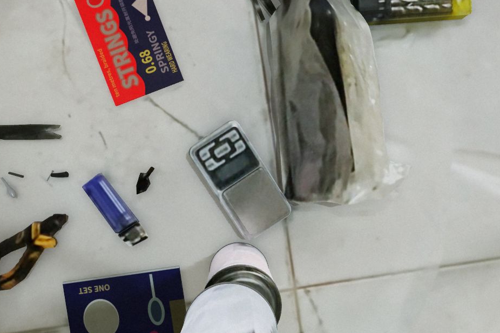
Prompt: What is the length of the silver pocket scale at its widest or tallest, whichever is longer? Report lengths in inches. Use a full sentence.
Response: From one end to the other, the silver pocket scale is roughly 4.6 inches.

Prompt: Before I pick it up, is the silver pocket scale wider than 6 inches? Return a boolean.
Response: false

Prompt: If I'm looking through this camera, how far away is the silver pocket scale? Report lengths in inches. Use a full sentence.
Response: The range from the camera to the silver pocket scale is 8.6 inches.

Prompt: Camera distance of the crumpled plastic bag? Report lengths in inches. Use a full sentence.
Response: The estimated depth of the crumpled plastic bag from the camera is 8.0 inches.

